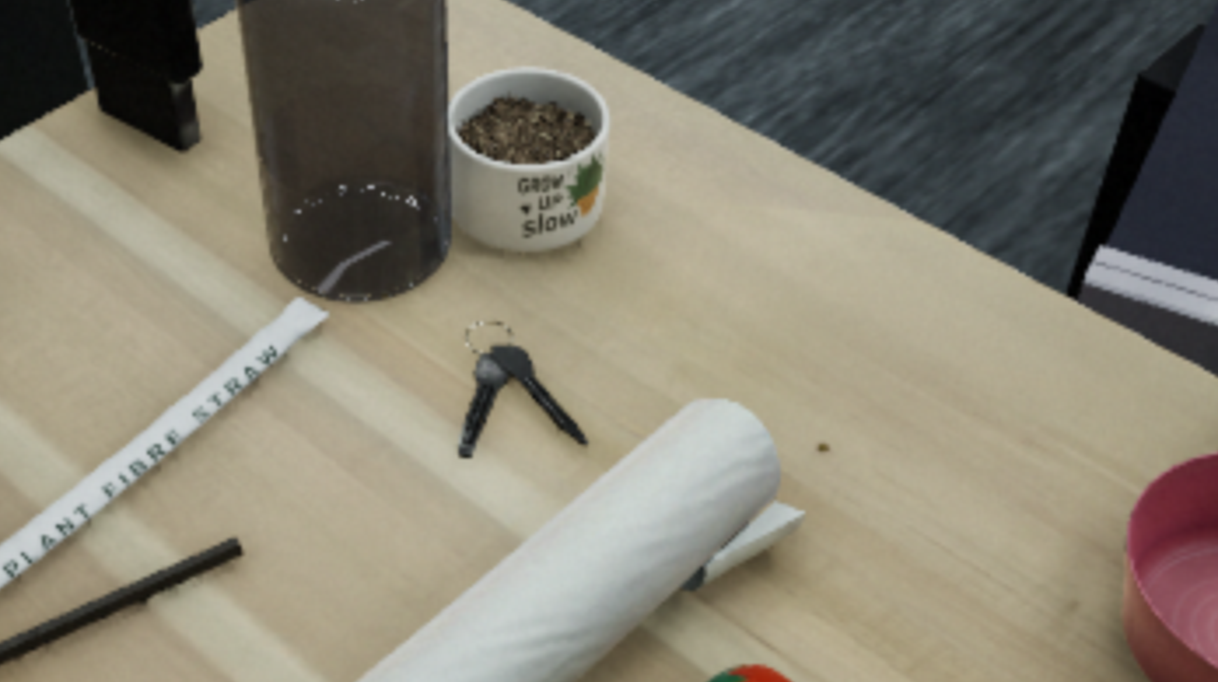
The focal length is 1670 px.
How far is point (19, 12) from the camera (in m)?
1.540
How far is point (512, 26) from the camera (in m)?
0.948
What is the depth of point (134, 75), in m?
0.856
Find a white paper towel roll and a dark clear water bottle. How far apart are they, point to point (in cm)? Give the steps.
White paper towel roll: pixel (544, 603), depth: about 61.3 cm
Dark clear water bottle: pixel (309, 36), depth: about 68.3 cm
Offset in the image plane: about 24.3 cm
Depth offset = 68.3 - 61.3 = 7.0 cm
Distance = sqrt(offset in the image plane^2 + depth offset^2) = sqrt(24.3^2 + 7.0^2) = 25.3 cm
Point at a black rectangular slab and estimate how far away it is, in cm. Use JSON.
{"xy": [155, 19], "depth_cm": 81.0}
